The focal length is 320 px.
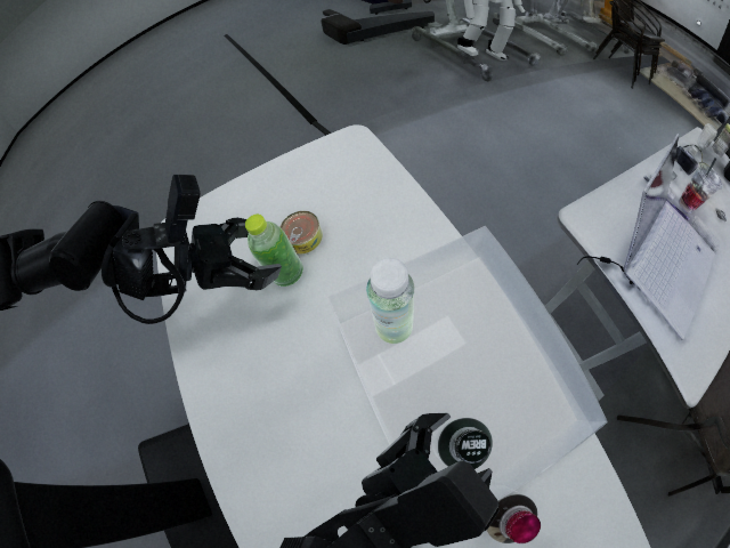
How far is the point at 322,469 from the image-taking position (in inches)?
16.07

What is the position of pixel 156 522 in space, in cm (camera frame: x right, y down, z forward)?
(-57.2, 68.1, 57.2)

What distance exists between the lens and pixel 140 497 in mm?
582

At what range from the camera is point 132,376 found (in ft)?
4.353

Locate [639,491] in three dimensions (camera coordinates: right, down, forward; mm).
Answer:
(1174, 930, 801)

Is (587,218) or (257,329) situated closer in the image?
(257,329)

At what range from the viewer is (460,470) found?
162 millimetres

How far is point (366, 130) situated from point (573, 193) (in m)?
1.398

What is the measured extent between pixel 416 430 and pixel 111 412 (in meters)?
1.784

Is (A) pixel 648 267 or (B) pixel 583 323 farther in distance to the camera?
(B) pixel 583 323

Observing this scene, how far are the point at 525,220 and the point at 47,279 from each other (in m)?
1.729

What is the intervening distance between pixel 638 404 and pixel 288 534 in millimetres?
1461

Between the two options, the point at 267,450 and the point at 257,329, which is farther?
the point at 257,329

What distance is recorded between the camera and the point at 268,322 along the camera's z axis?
52.5cm

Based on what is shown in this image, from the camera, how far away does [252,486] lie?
0.401 m

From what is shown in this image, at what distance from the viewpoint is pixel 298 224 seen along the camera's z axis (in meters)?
0.575

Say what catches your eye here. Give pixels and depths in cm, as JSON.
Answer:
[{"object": "laptop", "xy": [670, 242], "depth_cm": 58.4}, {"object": "green bottle", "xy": [275, 246], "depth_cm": 45.6}]

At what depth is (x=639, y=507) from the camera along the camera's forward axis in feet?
2.510
